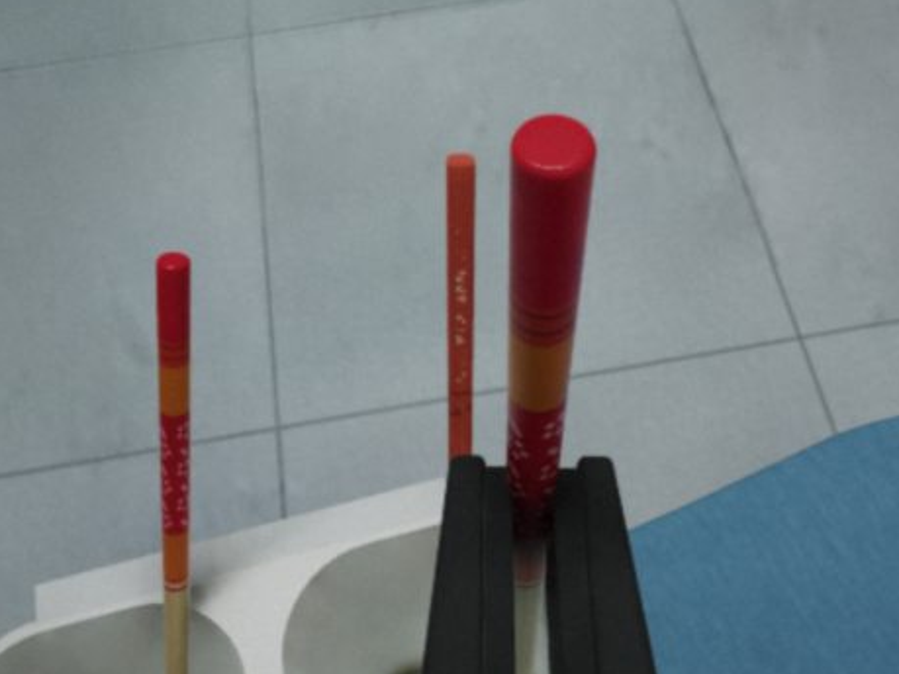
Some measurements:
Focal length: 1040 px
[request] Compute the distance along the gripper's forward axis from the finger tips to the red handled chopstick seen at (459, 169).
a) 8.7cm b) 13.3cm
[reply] a
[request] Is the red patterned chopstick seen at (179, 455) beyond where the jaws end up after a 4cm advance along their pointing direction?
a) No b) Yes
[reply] b
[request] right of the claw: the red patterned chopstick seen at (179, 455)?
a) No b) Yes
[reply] a
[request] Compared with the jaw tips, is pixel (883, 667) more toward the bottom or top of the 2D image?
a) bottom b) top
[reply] a
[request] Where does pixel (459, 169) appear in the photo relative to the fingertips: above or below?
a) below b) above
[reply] b
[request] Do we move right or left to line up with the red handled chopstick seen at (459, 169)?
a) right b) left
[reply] b
